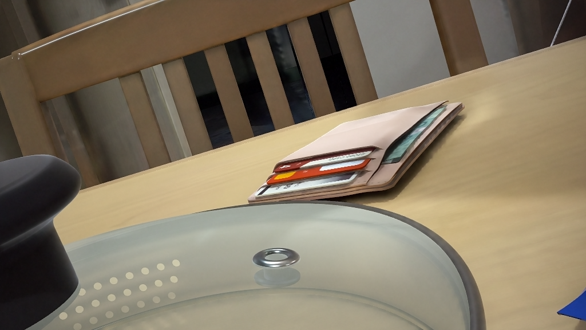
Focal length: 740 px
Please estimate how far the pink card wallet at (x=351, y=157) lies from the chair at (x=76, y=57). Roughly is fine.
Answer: approx 19 inches
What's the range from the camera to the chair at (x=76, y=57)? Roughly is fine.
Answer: Close to 29 inches.
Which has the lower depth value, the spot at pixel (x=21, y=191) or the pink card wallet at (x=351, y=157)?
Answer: The nearer one is the spot at pixel (x=21, y=191).
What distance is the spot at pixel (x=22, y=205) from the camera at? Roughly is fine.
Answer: It's about 6 inches away.
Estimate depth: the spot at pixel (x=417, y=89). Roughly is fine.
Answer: Roughly 19 inches.
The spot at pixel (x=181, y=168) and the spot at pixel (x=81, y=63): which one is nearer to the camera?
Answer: The closer one is the spot at pixel (x=181, y=168).
